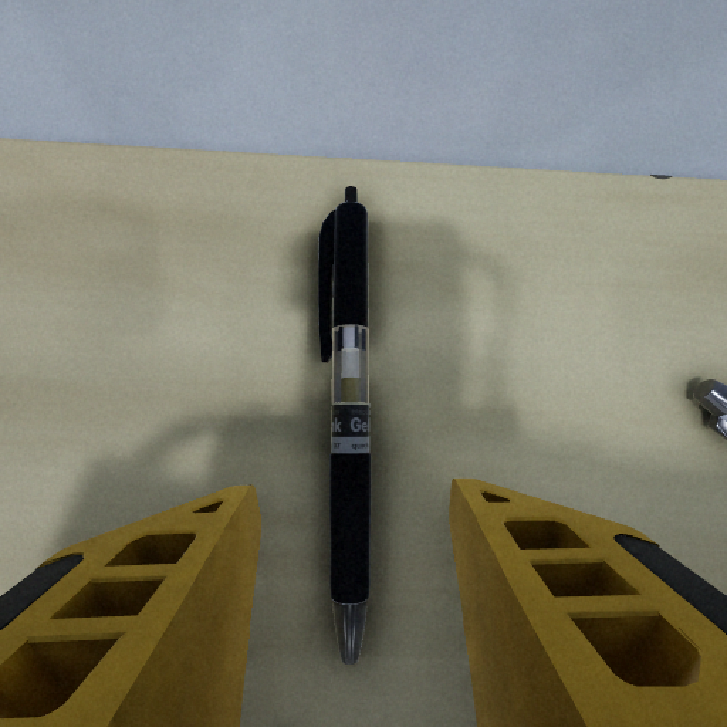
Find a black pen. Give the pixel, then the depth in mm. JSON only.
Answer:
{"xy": [351, 394], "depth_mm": 125}

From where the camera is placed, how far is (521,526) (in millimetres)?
72

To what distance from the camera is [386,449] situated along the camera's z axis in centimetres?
13.5

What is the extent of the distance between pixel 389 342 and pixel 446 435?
0.036 m

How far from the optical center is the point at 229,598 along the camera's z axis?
0.072 m

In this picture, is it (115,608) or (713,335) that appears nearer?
(115,608)

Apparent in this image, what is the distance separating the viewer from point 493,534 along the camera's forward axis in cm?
6.7

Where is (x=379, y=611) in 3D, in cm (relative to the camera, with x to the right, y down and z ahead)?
(0.5, 7.7, 12.7)

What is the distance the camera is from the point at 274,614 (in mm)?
126

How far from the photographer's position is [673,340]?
14.3cm

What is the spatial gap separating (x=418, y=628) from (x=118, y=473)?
10.6 centimetres

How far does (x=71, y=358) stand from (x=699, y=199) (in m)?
0.231

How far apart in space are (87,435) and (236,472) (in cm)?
5.0

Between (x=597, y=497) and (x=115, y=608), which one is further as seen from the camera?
(x=597, y=497)

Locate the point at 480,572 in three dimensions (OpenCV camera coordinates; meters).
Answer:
(0.020, 0.036, 0.070)

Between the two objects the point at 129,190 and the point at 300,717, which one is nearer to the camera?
the point at 300,717

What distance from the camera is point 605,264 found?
5.79 inches

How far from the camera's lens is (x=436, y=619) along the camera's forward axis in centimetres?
12.7
